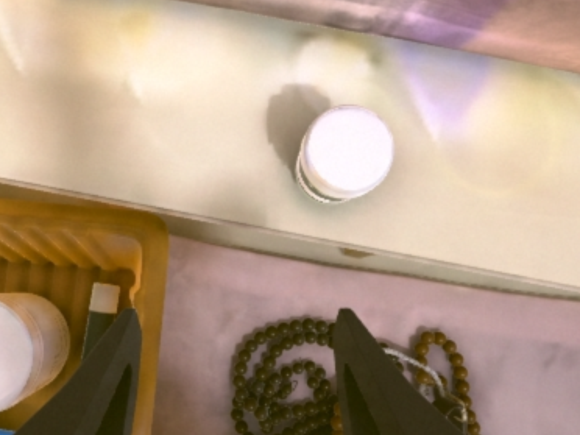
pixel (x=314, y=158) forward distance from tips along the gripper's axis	2.0 inches
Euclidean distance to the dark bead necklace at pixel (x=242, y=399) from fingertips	5.6 inches
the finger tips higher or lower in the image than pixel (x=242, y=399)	higher
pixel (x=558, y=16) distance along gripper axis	3.3 inches
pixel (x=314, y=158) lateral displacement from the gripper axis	1.0 inches to the right
